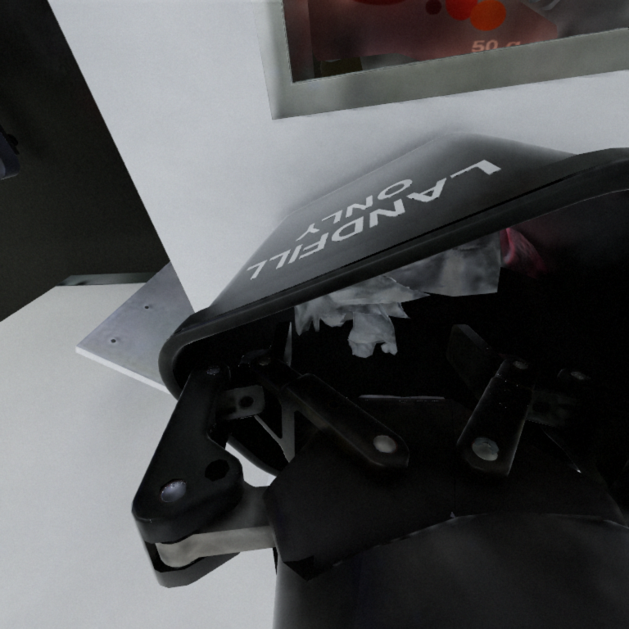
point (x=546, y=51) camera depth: 16 cm
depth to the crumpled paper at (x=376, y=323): 19 cm
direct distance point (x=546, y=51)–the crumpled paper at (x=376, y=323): 18 cm
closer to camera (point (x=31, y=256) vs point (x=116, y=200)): point (x=116, y=200)
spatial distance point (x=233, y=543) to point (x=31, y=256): 198 cm
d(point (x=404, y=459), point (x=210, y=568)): 6 cm
